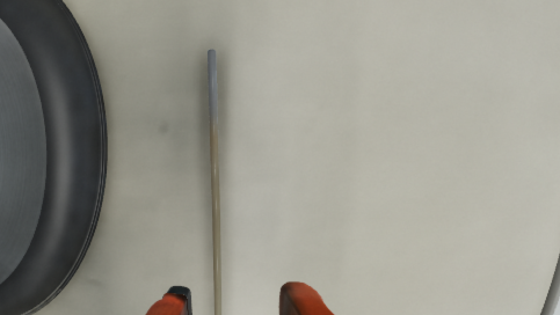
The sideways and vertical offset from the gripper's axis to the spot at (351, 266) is 2.8in right and 1.5in down.
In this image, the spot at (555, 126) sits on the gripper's right.
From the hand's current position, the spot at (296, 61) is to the right.
